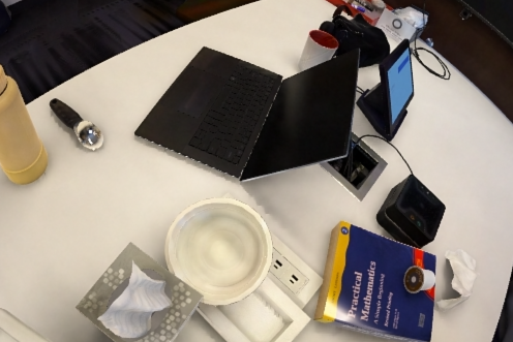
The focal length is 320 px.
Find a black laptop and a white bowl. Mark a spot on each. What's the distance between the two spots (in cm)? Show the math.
Black laptop: pixel (229, 88), depth ≈ 71.3 cm
White bowl: pixel (228, 249), depth ≈ 48.8 cm
Difference across the image ≈ 31.9 cm
Depth difference = 71.3 - 48.8 = 22.5 cm
Distance = √(difference across the image² + depth difference²) = √(31.9² + 22.5²) = 39.0 cm
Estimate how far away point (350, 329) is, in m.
0.48
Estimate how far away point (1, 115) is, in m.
0.36
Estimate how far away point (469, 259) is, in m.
0.61
